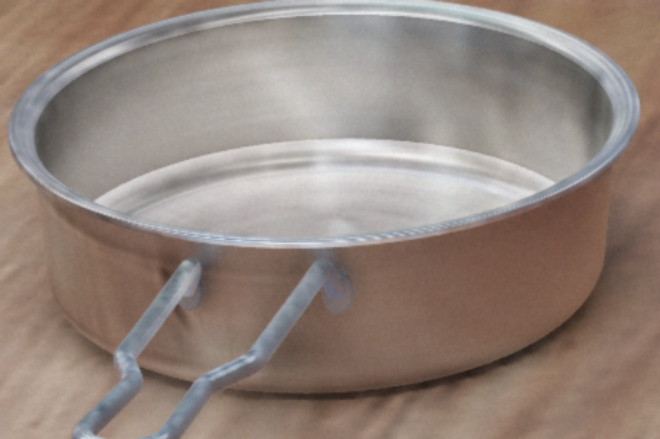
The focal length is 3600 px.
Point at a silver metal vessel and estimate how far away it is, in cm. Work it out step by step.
Location: (170, 223)
Edges: (46, 262), (633, 137)
Size in pixels = sqrt((633 - 46)**2 + (262 - 137)**2) = 600 px
True size ~ 9.3 cm
Distance = focal length * true size / size in pixels = 3600 * 9.3 / 600 = 55.8 cm
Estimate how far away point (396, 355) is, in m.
0.54
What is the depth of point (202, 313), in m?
0.54
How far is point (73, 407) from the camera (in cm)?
54.1
